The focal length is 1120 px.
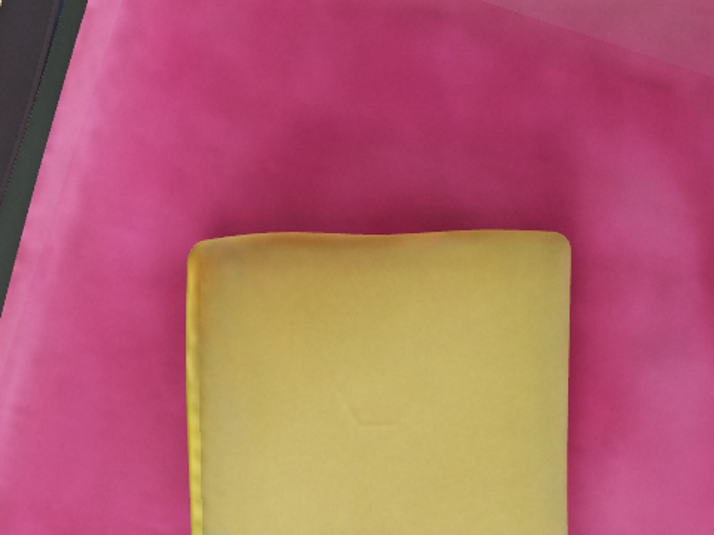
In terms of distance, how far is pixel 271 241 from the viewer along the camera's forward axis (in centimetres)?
19.5

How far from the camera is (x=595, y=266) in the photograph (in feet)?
0.75

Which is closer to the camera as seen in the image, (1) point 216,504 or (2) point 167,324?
(1) point 216,504

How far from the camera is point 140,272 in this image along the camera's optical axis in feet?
0.75

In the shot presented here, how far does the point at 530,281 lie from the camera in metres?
0.19

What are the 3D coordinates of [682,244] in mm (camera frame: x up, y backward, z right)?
(5, -227, 65)

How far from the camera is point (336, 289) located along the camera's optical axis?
0.633 feet

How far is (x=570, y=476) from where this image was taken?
23.3 cm

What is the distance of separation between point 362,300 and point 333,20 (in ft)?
0.20

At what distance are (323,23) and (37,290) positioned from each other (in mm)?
80

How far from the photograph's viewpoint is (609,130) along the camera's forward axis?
0.22 m

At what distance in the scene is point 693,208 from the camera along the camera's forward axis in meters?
0.23

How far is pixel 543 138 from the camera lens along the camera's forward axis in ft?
0.74

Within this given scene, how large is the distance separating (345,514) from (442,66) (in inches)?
3.52

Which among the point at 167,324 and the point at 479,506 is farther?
the point at 167,324

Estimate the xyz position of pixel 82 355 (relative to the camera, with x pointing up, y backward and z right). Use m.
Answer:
(-0.018, -0.229, -0.057)

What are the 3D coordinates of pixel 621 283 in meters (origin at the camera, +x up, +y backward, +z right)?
(-0.003, -0.228, 0.053)

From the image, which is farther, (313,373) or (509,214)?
(509,214)

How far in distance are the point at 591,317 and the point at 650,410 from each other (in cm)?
2.3

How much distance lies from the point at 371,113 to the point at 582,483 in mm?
88

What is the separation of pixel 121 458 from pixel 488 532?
0.08m
